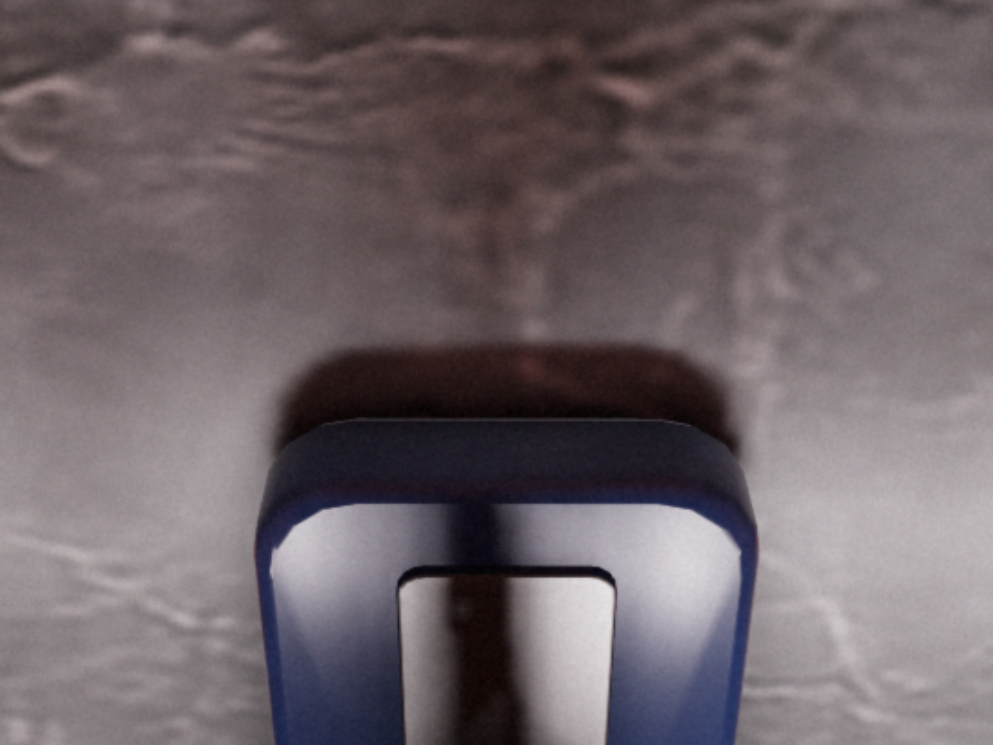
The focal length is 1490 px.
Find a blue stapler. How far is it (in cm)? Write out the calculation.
Position in the image: (445, 574)
Edges: (268, 687), (742, 687)
Size in pixels = 742 - 268 = 474 px
Actual size ~ 3.6 cm
Depth = focal length * actual size / size in pixels = 1490 * 3.6 / 474 = 11.3 cm
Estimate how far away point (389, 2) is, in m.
0.095
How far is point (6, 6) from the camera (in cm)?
9.5
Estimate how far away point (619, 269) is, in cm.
10.5
